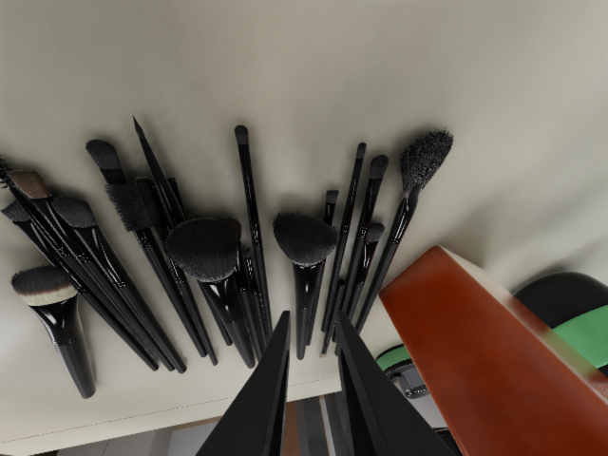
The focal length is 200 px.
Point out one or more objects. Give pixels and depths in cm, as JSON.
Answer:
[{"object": "black powder brush", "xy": [204, 238], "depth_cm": 9.1}, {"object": "black eyeshadow brush", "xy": [161, 274], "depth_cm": 11.3}, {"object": "black angled blush brush", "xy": [295, 237], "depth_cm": 9.8}, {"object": "thin black makeup brush", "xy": [361, 153], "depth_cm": 9.3}, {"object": "thin black angled brush", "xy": [10, 212], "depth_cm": 8.2}, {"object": "black foundation brush", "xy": [47, 301], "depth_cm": 10.5}]

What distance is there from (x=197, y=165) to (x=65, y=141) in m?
0.045

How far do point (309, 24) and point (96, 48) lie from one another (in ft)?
0.224

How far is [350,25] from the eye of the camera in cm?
6.9

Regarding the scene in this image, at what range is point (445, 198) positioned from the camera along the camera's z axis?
4.86 inches

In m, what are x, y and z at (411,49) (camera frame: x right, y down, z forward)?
(0.041, -0.068, 0.076)

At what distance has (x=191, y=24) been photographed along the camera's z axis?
63 mm

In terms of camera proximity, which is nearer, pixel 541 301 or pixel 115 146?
pixel 115 146

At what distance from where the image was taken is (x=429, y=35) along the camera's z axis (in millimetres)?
75

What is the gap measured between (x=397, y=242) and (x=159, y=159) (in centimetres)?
13.5

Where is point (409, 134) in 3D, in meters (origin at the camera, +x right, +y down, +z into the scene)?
(0.051, -0.045, 0.096)

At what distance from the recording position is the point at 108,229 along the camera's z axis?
99 millimetres

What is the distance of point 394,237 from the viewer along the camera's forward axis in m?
0.126

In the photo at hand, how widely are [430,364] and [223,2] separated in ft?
0.640

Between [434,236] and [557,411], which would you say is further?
[434,236]

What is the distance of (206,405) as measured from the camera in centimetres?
27.5

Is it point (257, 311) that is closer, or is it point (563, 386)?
point (563, 386)

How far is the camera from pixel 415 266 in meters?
0.153
